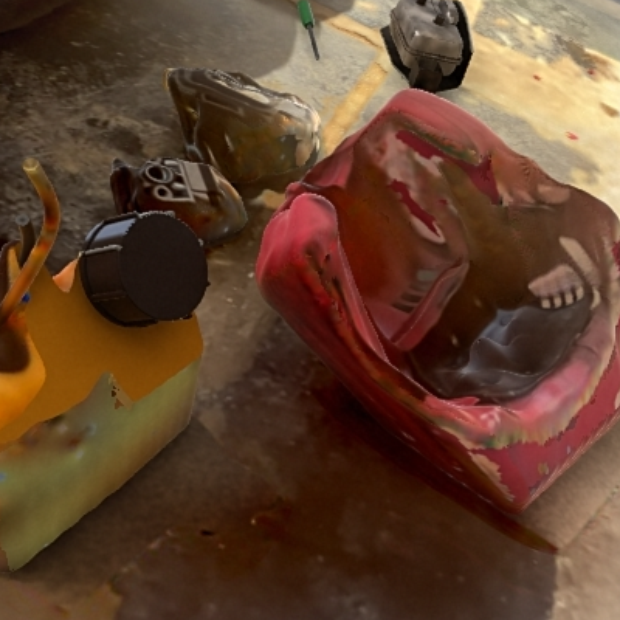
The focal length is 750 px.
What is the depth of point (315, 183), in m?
0.457
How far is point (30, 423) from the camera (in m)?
0.290
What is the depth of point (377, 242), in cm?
47.7
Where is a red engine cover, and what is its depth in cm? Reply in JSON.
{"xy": [462, 253], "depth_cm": 48.8}
